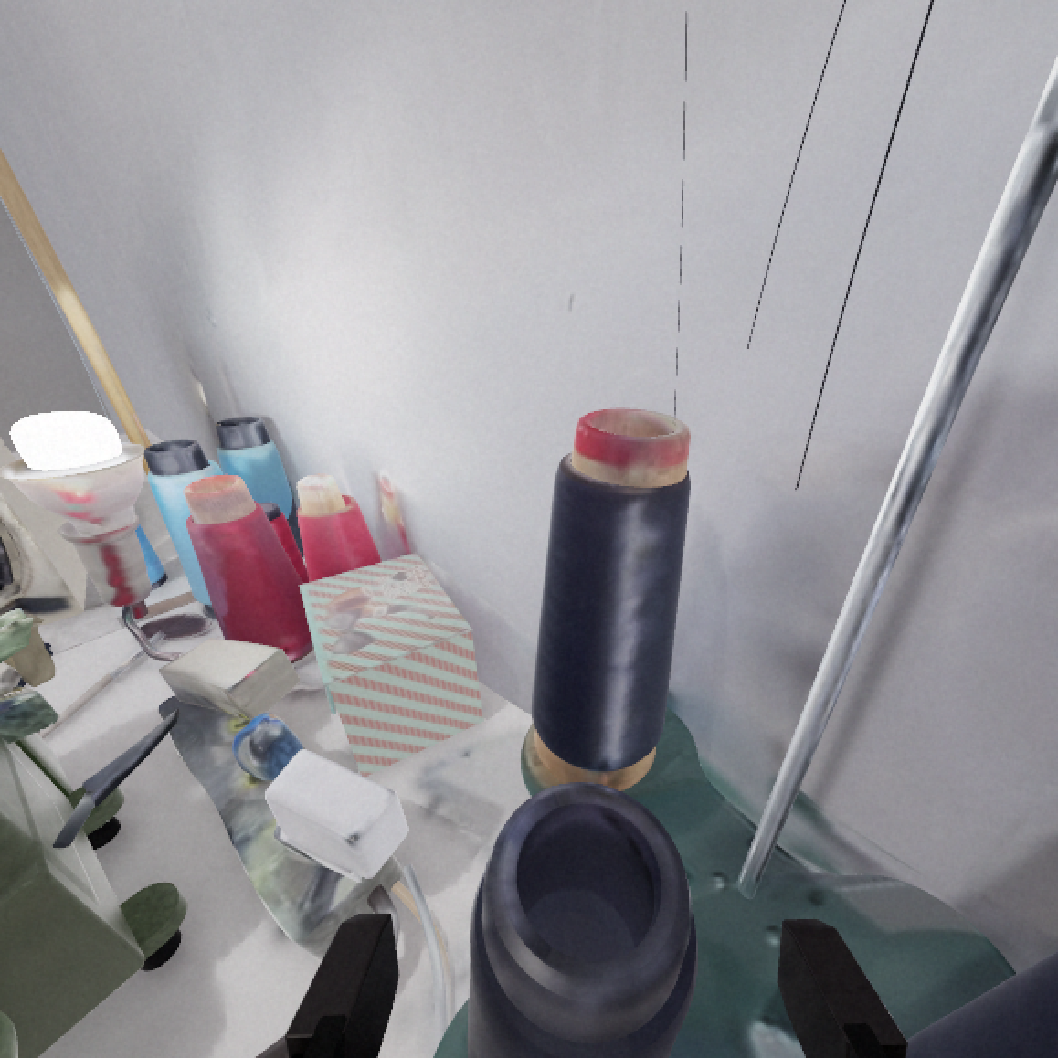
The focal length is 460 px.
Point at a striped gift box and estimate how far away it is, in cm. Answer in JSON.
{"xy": [412, 664], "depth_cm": 32.3}
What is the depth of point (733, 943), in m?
0.18
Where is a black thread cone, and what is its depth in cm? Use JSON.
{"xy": [581, 1026], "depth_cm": 6.2}
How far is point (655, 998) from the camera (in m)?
0.06
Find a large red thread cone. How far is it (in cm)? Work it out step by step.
Pixel: (329, 543)
Opposite edges: (318, 473), (345, 571)
Size in pixels = √((345 - 318)² + (571 - 473)²) = 102 px
Actual size ≈ 8.7 cm
Distance = focal length × actual size / size in pixels = 460 × 8.7 / 102 = 39.2 cm
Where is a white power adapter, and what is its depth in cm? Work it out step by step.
Pixel: (324, 790)
Opposite edges: (268, 785), (398, 847)
Size in pixels = √((398 - 268)² + (847 - 785)²) = 144 px
Actual size ≈ 7.3 cm
Distance = focal length × actual size / size in pixels = 460 × 7.3 / 144 = 23.3 cm
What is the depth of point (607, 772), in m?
0.22
